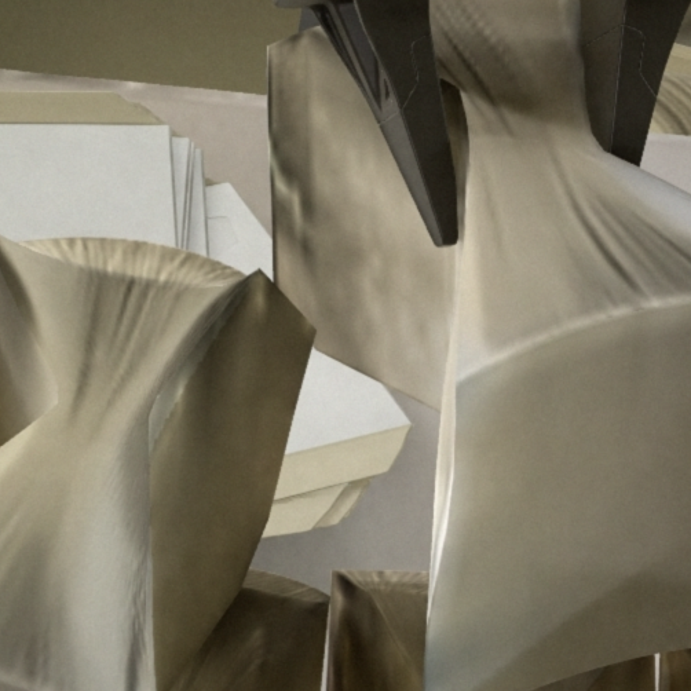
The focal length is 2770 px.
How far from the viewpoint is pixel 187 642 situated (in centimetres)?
70.6

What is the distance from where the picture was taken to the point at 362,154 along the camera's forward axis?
72.4cm

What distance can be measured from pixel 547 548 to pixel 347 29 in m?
0.142

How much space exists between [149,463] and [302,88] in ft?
0.451

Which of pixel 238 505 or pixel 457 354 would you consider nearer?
pixel 457 354

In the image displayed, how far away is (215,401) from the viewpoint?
0.673 m

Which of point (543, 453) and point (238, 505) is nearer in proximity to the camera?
point (543, 453)

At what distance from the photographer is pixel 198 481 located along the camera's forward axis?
0.678 m

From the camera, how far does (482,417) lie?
1.983ft

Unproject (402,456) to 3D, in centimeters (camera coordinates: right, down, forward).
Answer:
(2.0, 3.8, 95.5)

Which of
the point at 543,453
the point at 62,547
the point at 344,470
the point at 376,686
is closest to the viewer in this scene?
the point at 62,547

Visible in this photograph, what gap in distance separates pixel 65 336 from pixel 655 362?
0.139 m

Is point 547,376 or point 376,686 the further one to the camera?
point 376,686

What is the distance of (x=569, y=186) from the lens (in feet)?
2.131

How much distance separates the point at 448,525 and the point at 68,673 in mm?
102

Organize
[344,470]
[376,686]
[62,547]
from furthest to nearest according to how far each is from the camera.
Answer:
1. [344,470]
2. [376,686]
3. [62,547]

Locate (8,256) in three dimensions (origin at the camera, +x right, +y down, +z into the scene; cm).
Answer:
(-8.1, -2.1, 66.8)

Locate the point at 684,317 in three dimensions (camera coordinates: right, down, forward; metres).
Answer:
(0.075, -0.006, 0.615)

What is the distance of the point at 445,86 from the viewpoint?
69.0cm

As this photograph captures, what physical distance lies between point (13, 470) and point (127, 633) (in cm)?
5.4

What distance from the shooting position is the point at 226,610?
2.403ft

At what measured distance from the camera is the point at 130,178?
0.996m

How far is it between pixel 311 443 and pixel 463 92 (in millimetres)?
235
